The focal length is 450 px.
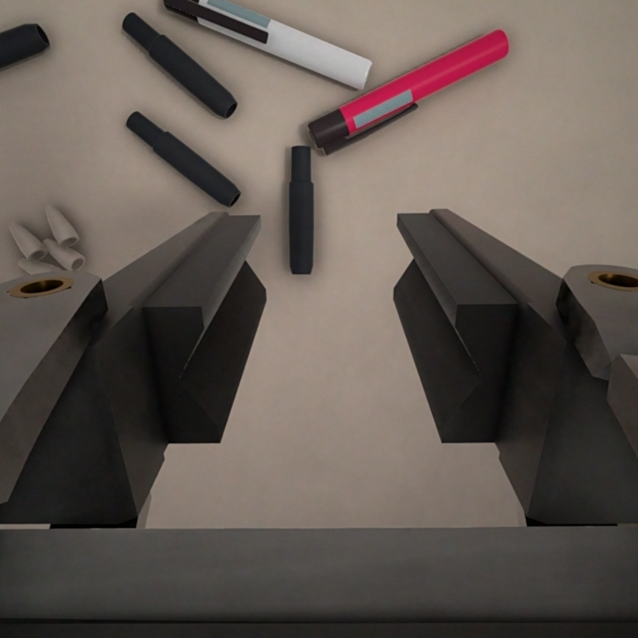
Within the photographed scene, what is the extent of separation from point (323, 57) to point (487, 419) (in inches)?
6.18

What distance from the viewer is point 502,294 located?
0.06 metres

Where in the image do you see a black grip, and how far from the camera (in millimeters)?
(299, 238), 179 millimeters

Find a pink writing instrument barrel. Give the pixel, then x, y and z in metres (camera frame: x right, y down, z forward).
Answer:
[326, 136], at (0.003, -0.071, 0.174)

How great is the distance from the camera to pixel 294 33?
0.17 meters

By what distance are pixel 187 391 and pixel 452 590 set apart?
46 mm

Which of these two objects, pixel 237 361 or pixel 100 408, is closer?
pixel 100 408

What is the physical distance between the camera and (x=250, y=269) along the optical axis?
0.359 feet

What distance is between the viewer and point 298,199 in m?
0.18

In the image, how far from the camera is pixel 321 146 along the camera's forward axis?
0.18 meters

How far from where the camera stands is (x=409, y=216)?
10.0 centimetres

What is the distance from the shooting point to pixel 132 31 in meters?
0.17

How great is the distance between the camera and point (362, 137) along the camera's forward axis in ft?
0.58

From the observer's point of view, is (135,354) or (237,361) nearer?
(135,354)

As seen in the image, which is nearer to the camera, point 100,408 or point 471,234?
point 100,408

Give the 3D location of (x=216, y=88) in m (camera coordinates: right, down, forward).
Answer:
(-0.039, -0.089, 0.172)

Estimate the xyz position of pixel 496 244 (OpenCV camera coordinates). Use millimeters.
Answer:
(30, -13, 75)

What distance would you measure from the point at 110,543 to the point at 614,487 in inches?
2.03
